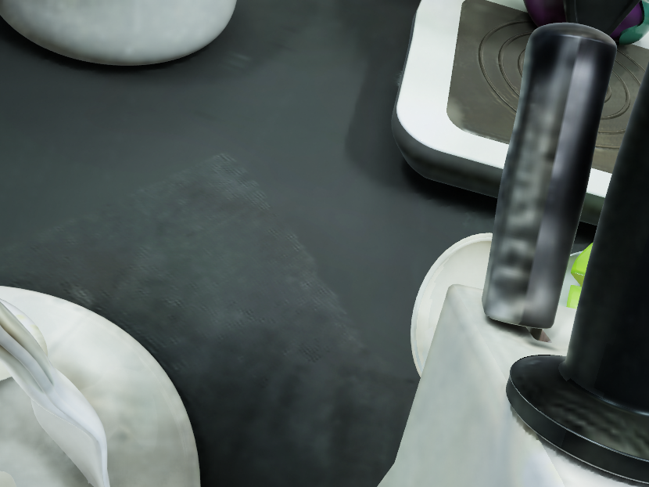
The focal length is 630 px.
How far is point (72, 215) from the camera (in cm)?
22.6
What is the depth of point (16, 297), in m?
0.188
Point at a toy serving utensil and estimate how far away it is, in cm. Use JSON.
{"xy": [26, 358], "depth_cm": 9.9}
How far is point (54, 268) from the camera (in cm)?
21.1
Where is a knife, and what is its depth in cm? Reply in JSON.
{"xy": [526, 200], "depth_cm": 9.4}
